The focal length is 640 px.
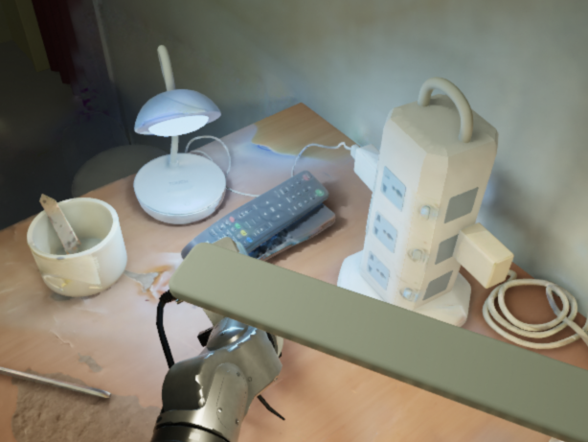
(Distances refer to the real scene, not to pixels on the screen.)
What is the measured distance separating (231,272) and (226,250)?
1.7cm

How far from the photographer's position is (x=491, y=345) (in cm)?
32.7

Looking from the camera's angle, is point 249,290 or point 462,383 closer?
point 462,383

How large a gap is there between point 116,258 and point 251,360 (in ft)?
1.05

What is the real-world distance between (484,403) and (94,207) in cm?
58.6

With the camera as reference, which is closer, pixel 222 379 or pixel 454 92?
pixel 222 379

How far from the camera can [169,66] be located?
0.66m

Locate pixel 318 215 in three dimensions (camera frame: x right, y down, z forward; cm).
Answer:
(3.2, -0.7, 83.3)

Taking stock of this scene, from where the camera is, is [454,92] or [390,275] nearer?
[454,92]

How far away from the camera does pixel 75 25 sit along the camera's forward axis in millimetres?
1948

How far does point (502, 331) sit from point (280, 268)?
44.4 centimetres

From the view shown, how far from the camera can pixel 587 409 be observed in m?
0.30

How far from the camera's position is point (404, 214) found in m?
0.62

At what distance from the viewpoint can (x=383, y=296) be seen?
719 millimetres

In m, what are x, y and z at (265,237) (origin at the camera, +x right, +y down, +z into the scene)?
(-0.034, 0.020, 0.785)

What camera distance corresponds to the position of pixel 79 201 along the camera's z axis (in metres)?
0.77

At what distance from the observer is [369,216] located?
68.4cm
